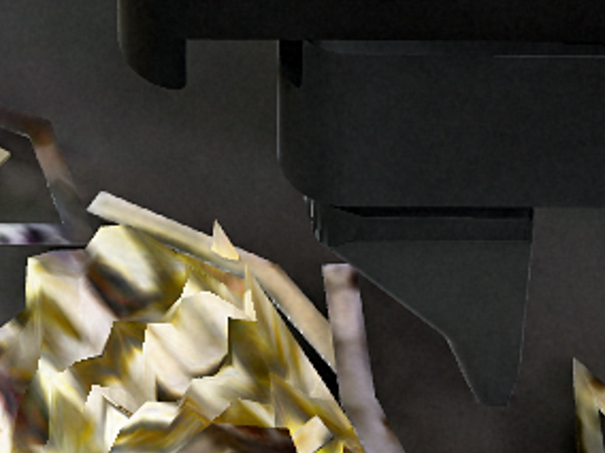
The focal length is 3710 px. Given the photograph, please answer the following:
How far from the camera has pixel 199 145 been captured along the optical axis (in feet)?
1.42

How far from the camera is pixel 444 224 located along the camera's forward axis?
1.076 feet

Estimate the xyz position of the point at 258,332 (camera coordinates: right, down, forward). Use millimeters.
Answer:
(-5, 12, 406)

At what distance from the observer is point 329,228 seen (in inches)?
13.02

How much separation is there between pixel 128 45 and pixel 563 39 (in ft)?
0.12

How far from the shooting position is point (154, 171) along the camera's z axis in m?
0.43

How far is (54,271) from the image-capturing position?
415 millimetres

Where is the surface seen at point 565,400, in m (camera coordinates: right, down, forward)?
(0.029, 0.019, 0.412)

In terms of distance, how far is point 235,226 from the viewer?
1.393 ft

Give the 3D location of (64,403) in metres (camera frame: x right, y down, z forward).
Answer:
(-0.025, 0.019, 0.399)

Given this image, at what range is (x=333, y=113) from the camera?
1.034 feet

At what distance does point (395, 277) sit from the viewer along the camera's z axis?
34.4 cm

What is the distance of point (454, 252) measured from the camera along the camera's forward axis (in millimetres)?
334

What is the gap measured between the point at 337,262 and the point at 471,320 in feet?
0.21
